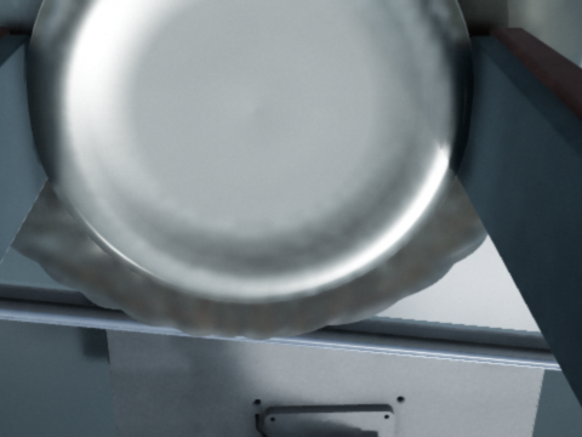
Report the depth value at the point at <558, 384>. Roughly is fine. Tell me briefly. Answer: Depth: 61 in.
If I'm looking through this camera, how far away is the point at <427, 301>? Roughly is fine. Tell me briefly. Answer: Looks like 8 in.
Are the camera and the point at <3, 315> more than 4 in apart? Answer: Yep.
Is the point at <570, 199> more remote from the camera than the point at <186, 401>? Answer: Nope.
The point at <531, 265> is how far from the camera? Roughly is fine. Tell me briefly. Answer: About 3 in from the camera.
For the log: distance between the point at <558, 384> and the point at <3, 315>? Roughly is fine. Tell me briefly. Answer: 59 in or so.
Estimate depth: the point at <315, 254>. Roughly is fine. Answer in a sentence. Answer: That's 4 in.
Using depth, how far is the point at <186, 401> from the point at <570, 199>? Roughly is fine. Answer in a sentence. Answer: It's about 40 in.
